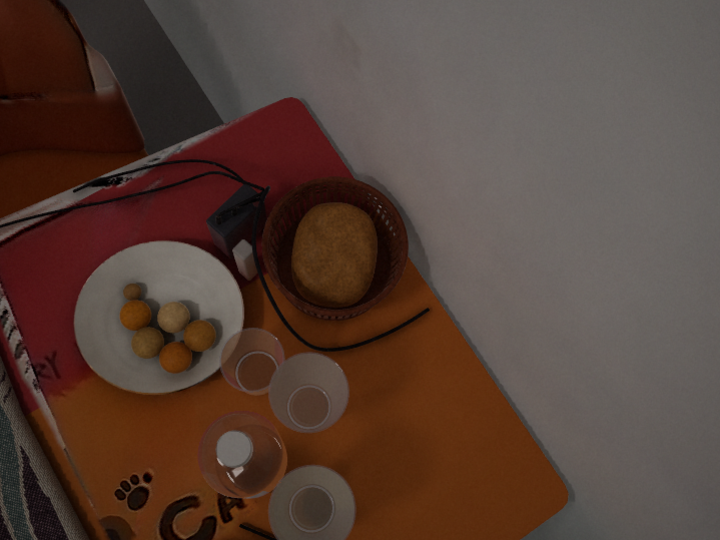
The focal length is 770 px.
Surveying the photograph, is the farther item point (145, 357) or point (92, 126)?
point (92, 126)

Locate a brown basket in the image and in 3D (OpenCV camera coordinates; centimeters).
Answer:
(374, 294), at (1.8, 3.0, 97.6)

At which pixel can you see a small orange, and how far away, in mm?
(177, 359), 907 mm

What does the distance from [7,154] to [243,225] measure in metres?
0.557

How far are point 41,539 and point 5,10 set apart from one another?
2.171 ft

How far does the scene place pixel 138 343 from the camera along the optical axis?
2.989 ft

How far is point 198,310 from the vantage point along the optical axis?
0.956 m

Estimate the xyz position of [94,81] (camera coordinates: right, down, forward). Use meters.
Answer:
(-0.372, -0.264, 1.080)

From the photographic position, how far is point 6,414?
890 mm

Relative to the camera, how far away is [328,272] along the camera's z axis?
92.2 centimetres

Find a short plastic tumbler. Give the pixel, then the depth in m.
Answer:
(263, 351), 0.949 m

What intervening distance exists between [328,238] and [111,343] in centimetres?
29.1

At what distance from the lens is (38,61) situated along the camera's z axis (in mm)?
1054

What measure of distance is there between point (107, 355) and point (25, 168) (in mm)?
480

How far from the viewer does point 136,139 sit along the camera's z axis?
123.1 centimetres

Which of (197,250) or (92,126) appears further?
(92,126)

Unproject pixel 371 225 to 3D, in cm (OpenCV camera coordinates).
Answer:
(1.3, -5.4, 93.8)

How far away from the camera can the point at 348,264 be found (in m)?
0.922

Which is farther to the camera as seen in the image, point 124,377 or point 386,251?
point 386,251

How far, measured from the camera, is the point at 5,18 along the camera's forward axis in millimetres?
1011
